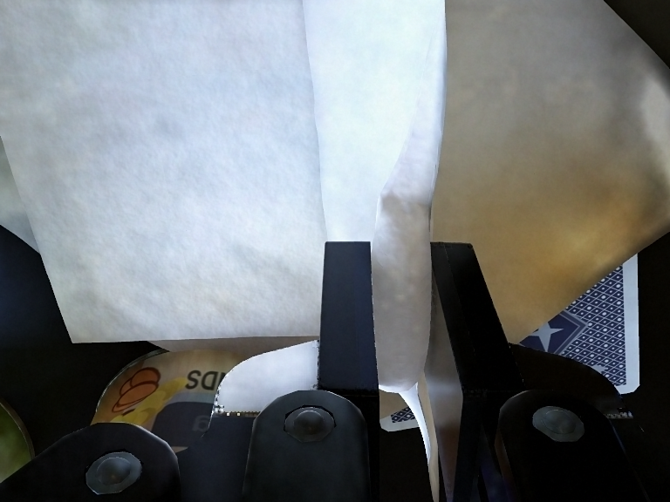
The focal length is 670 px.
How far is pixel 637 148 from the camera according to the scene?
18.0cm

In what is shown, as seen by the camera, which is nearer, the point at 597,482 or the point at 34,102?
the point at 597,482

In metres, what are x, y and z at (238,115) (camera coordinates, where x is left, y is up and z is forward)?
(0.025, 0.036, 0.174)

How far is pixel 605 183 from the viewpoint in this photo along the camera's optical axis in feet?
0.61

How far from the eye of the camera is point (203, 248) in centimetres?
19.4

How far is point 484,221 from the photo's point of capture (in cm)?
19.2

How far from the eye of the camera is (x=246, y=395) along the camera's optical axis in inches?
3.12

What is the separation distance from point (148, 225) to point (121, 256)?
0.55 inches

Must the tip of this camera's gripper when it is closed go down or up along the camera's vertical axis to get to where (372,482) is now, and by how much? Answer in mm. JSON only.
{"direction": "down", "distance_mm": 21}

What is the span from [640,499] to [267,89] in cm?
13.6

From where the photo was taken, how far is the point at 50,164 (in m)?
0.18

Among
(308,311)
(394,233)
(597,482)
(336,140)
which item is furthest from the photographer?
(308,311)

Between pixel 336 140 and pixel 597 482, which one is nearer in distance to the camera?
pixel 597 482

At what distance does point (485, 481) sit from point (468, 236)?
0.411ft

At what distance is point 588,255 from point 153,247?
0.420 ft

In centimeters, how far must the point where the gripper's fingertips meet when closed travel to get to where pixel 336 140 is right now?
7.1

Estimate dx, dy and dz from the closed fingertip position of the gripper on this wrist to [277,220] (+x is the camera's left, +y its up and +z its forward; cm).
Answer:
(2.6, 1.6, 7.6)

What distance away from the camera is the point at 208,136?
17.7 cm

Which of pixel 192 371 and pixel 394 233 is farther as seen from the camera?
pixel 192 371

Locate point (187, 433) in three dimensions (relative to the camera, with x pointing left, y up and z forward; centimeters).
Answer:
(4.1, -5.0, 18.4)

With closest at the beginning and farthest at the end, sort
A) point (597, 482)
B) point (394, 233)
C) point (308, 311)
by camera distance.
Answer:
point (597, 482)
point (394, 233)
point (308, 311)

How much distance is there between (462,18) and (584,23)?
1.19 inches

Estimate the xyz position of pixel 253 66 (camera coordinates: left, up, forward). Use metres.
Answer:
(0.021, 0.047, 0.168)

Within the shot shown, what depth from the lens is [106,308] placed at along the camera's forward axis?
0.667 feet

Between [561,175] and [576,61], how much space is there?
3.1 cm

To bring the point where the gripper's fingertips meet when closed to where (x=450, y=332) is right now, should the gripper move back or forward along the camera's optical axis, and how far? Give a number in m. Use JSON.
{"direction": "back", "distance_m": 0.027}

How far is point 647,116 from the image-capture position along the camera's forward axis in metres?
0.18
